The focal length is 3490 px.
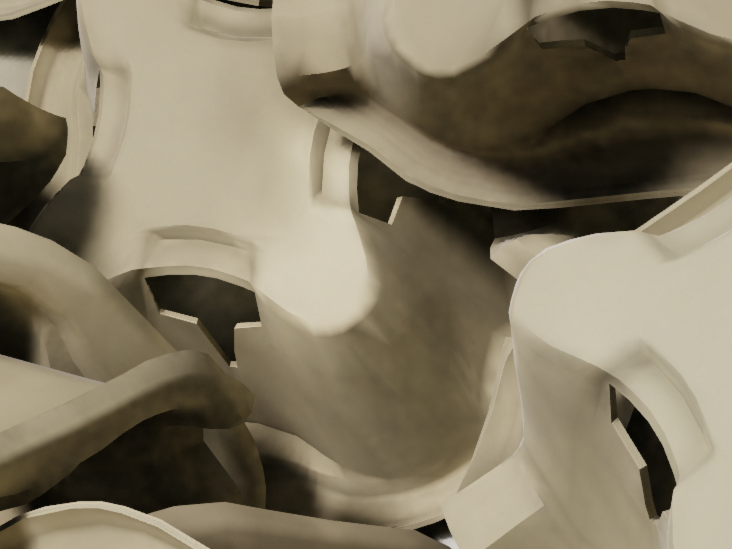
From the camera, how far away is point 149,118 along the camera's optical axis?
567mm

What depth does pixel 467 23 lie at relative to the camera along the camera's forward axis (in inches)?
19.59

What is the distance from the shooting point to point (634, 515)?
0.45 metres

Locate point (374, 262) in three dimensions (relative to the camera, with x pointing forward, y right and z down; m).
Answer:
(0.549, 0.001, -0.002)

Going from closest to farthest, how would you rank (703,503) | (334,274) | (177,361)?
(703,503) < (177,361) < (334,274)

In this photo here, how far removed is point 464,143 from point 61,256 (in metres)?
0.06

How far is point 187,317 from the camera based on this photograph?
0.57 m

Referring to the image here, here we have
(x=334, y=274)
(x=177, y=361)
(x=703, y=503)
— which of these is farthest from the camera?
(x=334, y=274)

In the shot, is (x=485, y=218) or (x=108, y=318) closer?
(x=108, y=318)

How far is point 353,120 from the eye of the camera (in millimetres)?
547

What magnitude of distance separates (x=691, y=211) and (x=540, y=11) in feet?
0.12

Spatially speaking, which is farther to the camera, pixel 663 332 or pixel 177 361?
pixel 177 361

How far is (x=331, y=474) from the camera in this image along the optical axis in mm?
584

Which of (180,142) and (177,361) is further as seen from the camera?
(180,142)

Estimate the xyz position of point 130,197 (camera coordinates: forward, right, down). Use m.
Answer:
(0.564, -0.038, -0.012)

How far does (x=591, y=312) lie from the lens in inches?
17.27

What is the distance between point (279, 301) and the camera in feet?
1.81

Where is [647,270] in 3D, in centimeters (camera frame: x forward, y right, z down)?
(43.8, 3.5, -0.1)

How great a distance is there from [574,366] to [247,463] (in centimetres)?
13.8

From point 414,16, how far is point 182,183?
7.6 centimetres

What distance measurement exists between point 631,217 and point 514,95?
0.06 metres

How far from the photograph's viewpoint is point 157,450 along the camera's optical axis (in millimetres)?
546

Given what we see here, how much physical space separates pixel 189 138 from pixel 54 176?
0.06m
